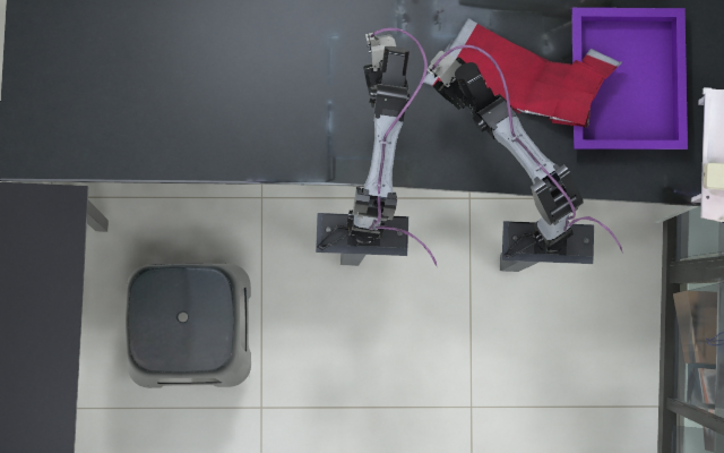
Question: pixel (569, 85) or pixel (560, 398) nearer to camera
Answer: pixel (569, 85)

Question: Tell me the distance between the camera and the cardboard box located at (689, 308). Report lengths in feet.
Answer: 16.0

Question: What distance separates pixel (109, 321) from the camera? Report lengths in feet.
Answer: 16.8

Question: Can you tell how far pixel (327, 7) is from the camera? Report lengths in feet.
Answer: 14.7

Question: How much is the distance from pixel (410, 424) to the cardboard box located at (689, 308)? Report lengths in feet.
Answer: 2.8

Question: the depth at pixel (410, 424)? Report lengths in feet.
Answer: 16.9

